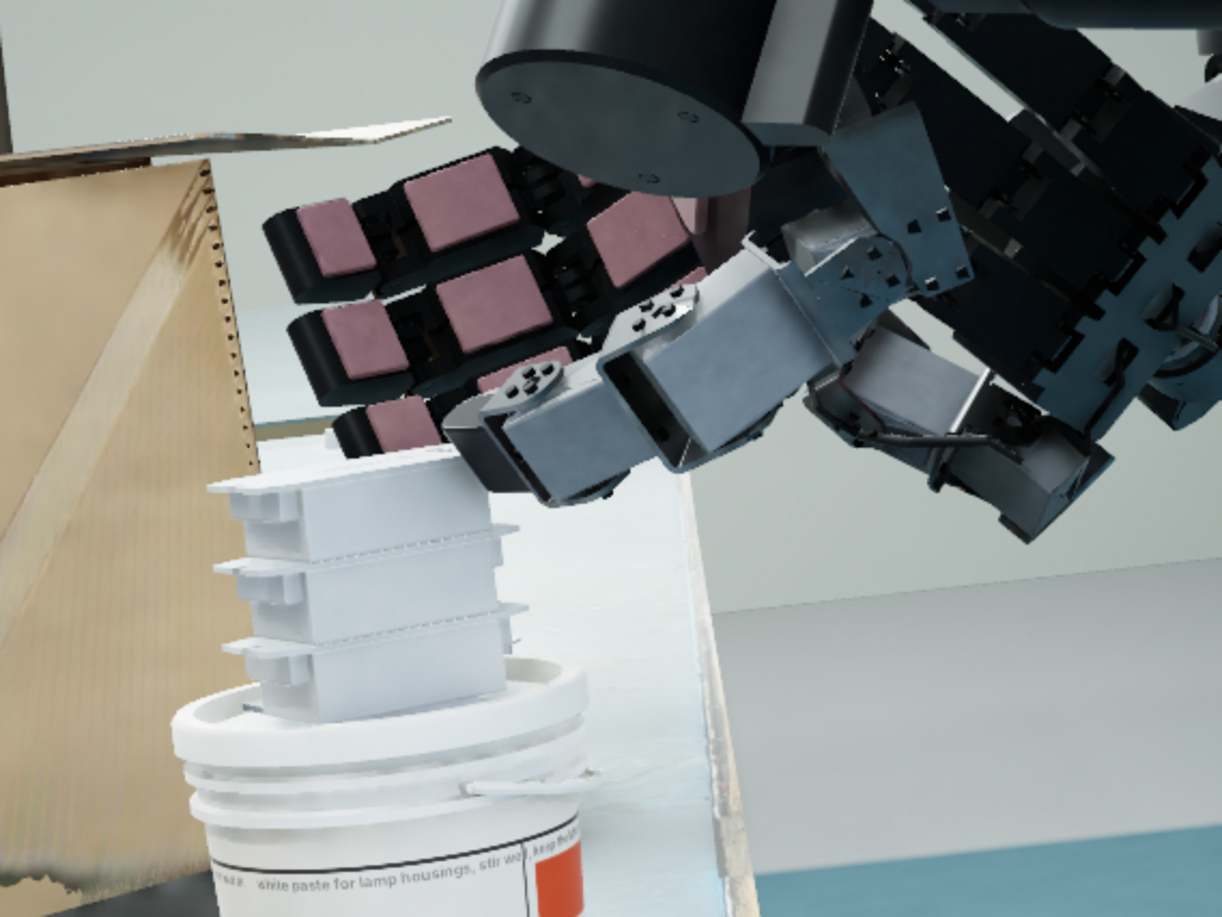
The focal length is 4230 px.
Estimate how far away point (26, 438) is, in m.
1.441
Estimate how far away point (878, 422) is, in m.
1.513
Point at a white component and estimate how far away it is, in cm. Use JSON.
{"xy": [409, 601], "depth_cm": 119.6}
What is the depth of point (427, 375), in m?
1.281
